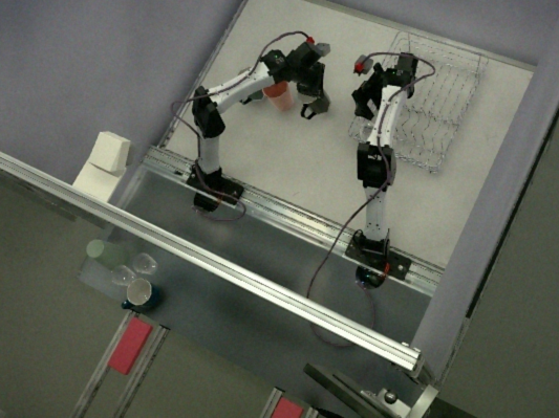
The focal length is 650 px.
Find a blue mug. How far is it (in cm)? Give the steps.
Location: (144, 292)
Opposite edges: (127, 293), (159, 293)
Span in pixels = 159 − 127 = 32 px
True span ≈ 9.8 cm
Distance from the camera = focal length × true span ÷ span in pixels = 650 × 9.8 ÷ 32 = 199.1 cm
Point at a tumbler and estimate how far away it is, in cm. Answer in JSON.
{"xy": [144, 264], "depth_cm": 212.4}
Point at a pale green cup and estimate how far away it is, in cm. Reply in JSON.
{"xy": [105, 254], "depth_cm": 205.8}
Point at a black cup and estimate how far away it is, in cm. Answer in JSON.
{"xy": [310, 105], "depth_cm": 203.6}
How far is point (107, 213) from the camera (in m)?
1.138
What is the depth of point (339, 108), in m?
2.176
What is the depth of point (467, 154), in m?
2.034
